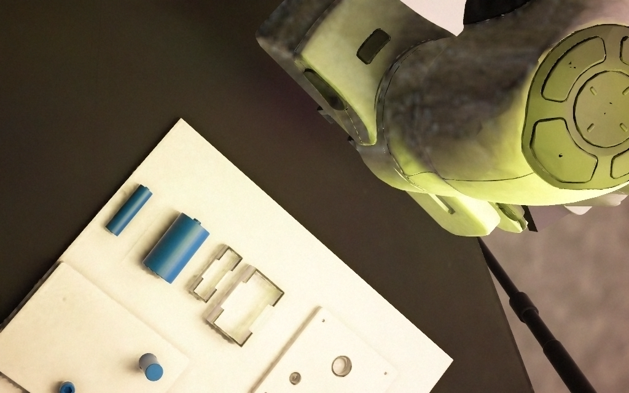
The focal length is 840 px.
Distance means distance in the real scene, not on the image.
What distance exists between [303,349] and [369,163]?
374mm

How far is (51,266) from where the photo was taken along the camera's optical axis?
29.49 inches

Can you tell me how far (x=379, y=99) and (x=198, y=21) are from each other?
0.371 m

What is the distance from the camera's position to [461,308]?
896 millimetres

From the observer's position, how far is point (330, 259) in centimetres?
83.5

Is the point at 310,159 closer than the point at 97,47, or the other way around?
the point at 97,47

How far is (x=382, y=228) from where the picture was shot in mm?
859

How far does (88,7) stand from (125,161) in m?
0.141

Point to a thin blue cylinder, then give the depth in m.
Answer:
[120,218], 0.748 m

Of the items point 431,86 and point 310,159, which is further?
point 310,159

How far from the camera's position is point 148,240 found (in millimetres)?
772

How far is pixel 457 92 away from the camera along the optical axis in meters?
0.377

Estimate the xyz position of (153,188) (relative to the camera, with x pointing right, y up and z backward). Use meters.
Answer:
(-0.148, 0.008, -0.771)

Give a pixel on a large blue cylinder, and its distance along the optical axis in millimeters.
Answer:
(175, 237), 751 millimeters

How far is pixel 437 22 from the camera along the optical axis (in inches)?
56.66

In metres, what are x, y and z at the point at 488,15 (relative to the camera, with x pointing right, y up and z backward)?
(0.084, 0.087, -0.404)

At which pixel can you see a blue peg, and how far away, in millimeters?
(150, 369), 731 millimeters

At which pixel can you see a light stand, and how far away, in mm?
[526, 311], 1181 mm

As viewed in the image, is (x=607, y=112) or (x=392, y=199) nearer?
(x=607, y=112)

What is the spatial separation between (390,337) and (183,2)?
0.391 metres

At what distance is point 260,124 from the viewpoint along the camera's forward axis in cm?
80.8
